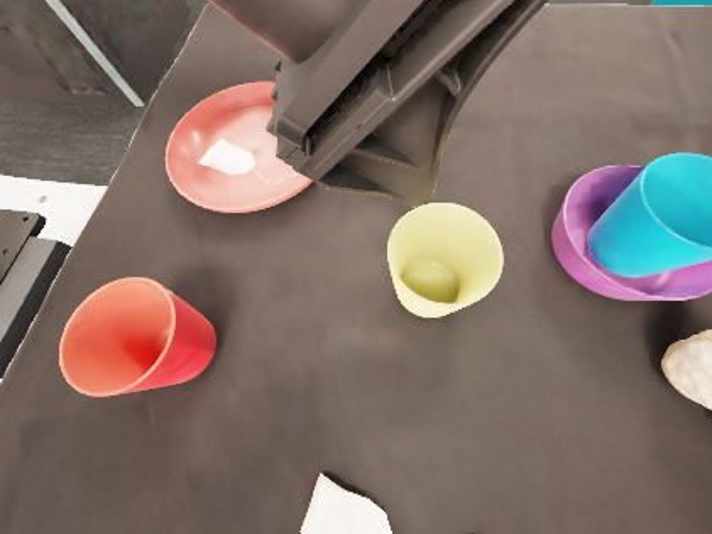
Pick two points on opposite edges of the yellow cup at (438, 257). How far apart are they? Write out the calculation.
Real size: about 7.7 cm
Edge pixels: (392, 276), (497, 234)
Apparent size = sqrt((497 - 392)^2 + (276 - 234)^2) = 113 px
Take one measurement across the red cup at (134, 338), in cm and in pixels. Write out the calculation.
Real size: about 7.8 cm
Edge pixels: (123, 279), (145, 390)
Apparent size = sqrt((145 - 123)^2 + (390 - 279)^2) = 113 px
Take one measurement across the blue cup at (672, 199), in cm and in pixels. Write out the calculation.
Real size: about 7.8 cm
Edge pixels: (662, 157), (689, 265)
Apparent size = sqrt((689 - 662)^2 + (265 - 157)^2) = 111 px
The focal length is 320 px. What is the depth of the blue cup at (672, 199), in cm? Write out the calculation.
Depth = focal length * real size / apparent size = 320 * 7.8 / 111 = 22.5 cm
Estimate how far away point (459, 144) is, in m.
0.357
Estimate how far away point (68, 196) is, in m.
0.551
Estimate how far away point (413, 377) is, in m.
0.265
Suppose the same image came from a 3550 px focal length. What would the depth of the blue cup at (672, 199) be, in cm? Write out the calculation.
Depth = focal length * real size / apparent size = 3550 * 7.8 / 111 = 249.5 cm
